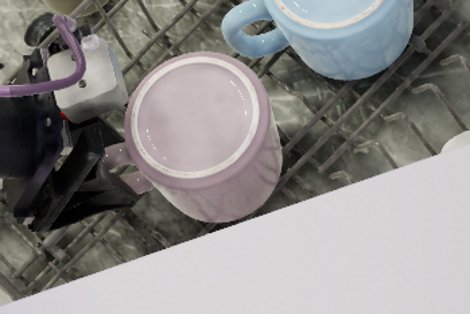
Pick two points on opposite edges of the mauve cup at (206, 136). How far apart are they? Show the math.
Actual span ≈ 11.9 cm
Endpoints: (130, 98), (279, 173)
Span in pixels = √((279 - 130)² + (173 - 98)²) = 167 px
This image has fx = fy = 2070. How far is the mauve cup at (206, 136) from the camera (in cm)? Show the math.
Distance = focal length × actual span / span in pixels = 2070 × 11.9 / 167 = 147.5 cm
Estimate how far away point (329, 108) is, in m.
1.49
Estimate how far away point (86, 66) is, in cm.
132.6
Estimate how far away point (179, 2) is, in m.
1.58
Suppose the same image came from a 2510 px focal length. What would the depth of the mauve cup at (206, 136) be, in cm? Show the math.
Distance = focal length × actual span / span in pixels = 2510 × 11.9 / 167 = 178.9 cm
